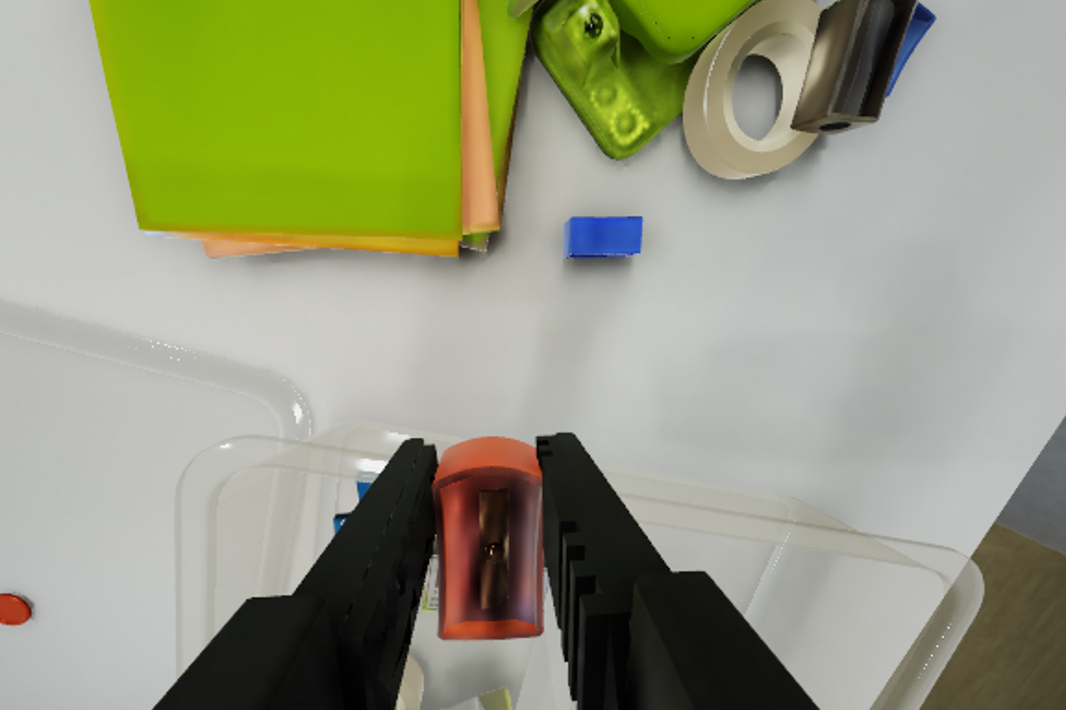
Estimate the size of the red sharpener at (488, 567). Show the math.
True size ≈ 3.6 cm
Opposite edges: (485, 436), (490, 639)
Size in pixels = √((490 - 485)² + (639 - 436)²) = 203 px
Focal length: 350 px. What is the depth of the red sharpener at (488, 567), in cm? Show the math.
Distance from the camera = focal length × true size / size in pixels = 350 × 3.6 / 203 = 6.2 cm
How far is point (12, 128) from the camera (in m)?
0.123
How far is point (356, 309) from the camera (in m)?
0.142
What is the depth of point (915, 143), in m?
0.133
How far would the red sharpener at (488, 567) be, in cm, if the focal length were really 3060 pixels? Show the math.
Distance from the camera = focal length × true size / size in pixels = 3060 × 3.6 / 203 = 54.3 cm
